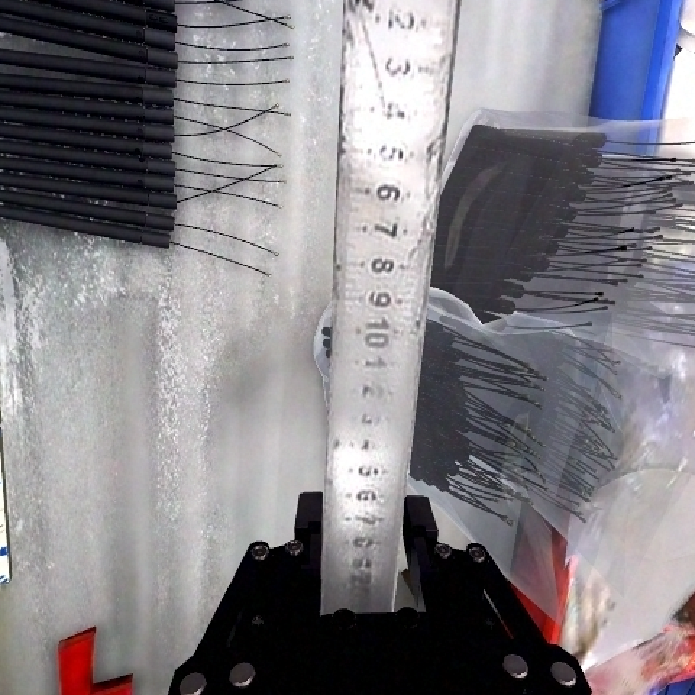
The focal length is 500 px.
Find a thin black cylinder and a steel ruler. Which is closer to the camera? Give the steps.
Thin black cylinder: pixel (102, 212), depth ≈ 30.6 cm
Steel ruler: pixel (375, 343), depth ≈ 15.3 cm
Depths: 15.3 < 30.6
Closer to the camera: steel ruler
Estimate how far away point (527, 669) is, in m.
0.110
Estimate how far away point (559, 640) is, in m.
0.478
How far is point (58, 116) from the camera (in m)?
0.286
